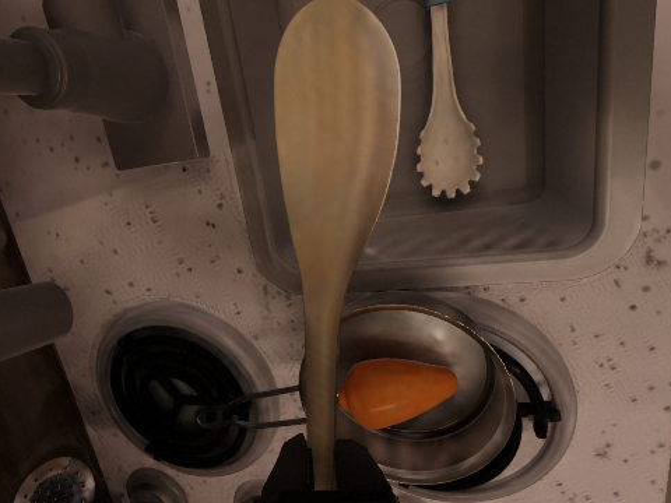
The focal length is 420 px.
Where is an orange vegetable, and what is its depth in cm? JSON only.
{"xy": [380, 383], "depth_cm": 19.2}
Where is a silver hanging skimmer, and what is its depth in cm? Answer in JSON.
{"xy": [65, 461], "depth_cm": 29.2}
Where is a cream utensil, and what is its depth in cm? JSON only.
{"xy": [453, 164], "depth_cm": 25.6}
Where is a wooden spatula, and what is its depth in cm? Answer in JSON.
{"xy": [355, 84], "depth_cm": 10.1}
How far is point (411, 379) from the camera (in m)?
0.19
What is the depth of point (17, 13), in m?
0.23
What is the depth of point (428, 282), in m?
0.22
